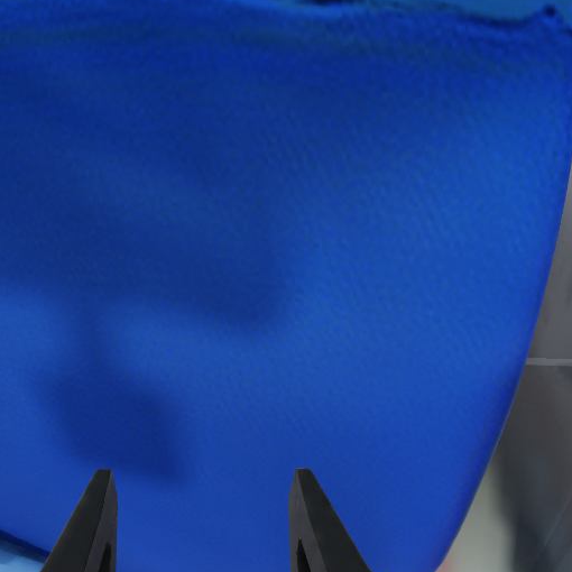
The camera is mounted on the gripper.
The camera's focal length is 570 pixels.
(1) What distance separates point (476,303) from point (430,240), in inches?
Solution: Approximately 1.0 inches.
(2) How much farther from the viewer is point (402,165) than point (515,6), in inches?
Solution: Point (402,165) is farther by 0.9 inches.
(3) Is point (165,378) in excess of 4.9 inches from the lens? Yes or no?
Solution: yes
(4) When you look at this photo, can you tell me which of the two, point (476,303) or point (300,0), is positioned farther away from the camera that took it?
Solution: Point (476,303) is the farther one.
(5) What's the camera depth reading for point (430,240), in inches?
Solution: Approximately 6.1 inches.
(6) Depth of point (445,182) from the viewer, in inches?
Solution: The depth is 5.8 inches.
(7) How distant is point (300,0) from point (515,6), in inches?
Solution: It's about 2.1 inches.
